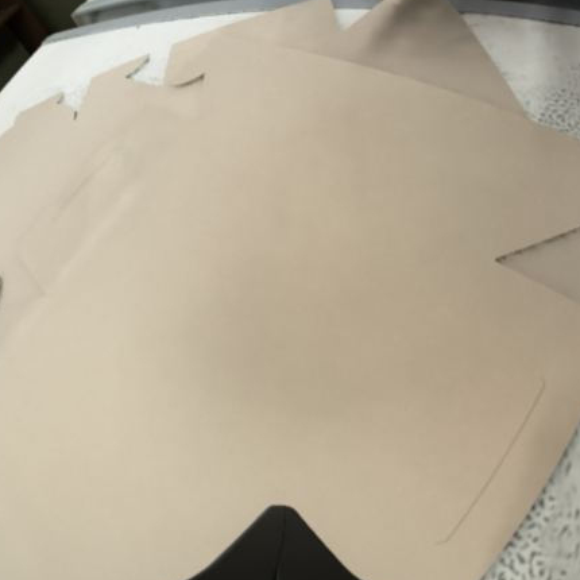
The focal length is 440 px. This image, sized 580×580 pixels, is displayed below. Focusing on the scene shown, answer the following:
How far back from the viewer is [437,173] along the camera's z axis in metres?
0.179

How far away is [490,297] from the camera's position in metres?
0.151

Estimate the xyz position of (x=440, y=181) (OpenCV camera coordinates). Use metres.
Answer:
(0.065, -0.046, 0.177)

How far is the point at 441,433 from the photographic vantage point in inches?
5.42

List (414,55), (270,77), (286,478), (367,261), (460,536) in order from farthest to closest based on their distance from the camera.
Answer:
(270,77), (414,55), (367,261), (286,478), (460,536)

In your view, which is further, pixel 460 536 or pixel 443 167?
pixel 443 167

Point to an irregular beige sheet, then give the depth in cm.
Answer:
(209, 390), 16.8 cm

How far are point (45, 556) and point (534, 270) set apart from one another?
0.242 m

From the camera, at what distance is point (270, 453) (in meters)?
0.151

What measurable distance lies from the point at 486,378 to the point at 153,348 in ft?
0.440

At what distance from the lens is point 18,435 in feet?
0.603

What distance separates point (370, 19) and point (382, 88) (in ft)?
0.253

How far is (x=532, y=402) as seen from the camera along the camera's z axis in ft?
0.432

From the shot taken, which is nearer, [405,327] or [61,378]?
[405,327]

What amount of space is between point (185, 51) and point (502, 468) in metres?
0.323

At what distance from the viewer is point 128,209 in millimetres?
224

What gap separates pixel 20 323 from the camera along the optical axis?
0.214 meters

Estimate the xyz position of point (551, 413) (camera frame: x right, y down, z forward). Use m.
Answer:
(0.088, 0.045, 0.128)
